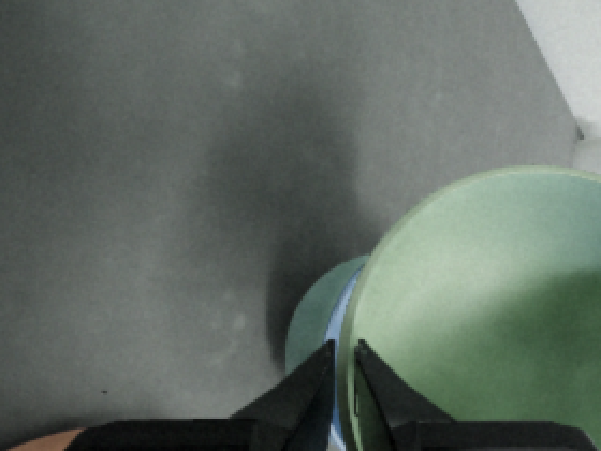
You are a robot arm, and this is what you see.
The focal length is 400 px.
<question>Which is farther away in this picture, point x=299, y=235 or point x=518, y=144?</question>
<answer>point x=518, y=144</answer>
<question>Compute the depth of point x=265, y=123 in camera coordinates. Use mm.</question>
<answer>about 292 millimetres</answer>
<question>Which of these is closer to the viewer: point x=338, y=295 or point x=415, y=312?</question>
<answer>point x=415, y=312</answer>
